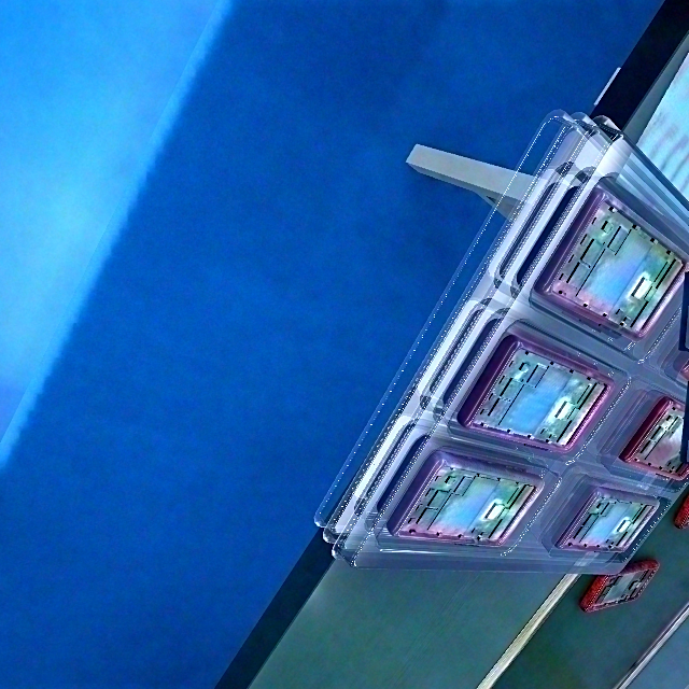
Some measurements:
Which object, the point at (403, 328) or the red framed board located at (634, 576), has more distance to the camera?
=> The point at (403, 328).
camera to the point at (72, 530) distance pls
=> 110.4 cm.
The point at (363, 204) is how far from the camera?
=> 106.3 cm.
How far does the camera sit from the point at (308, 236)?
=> 104.2 cm.
